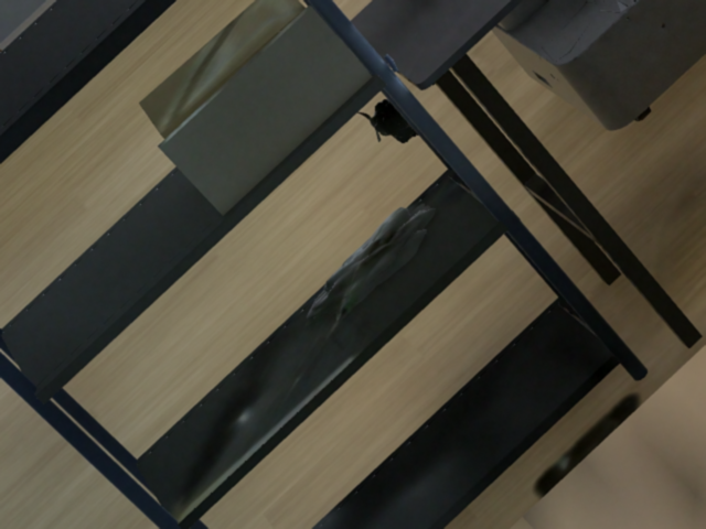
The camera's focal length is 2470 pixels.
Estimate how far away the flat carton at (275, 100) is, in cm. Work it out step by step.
True span: about 33.0 cm
Edge pixels: (190, 180), (340, 40)
Span in pixels = sqrt((340 - 190)^2 + (180 - 40)^2) = 205 px
Depth = focal length * true span / span in pixels = 2470 * 33.0 / 205 = 397.6 cm
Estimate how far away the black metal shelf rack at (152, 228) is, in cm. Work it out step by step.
True span: about 80.2 cm
Edge pixels: (150, 519), (484, 178)
Span in pixels = sqrt((484 - 150)^2 + (519 - 178)^2) = 477 px
Depth = focal length * true span / span in pixels = 2470 * 80.2 / 477 = 415.3 cm
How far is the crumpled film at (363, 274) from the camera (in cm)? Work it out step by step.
True span: about 29.2 cm
Edge pixels: (315, 324), (430, 206)
Span in pixels = sqrt((430 - 315)^2 + (324 - 206)^2) = 165 px
Depth = focal length * true span / span in pixels = 2470 * 29.2 / 165 = 437.1 cm
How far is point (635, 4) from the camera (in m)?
4.81
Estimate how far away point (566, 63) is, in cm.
482.3
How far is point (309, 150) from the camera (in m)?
4.00
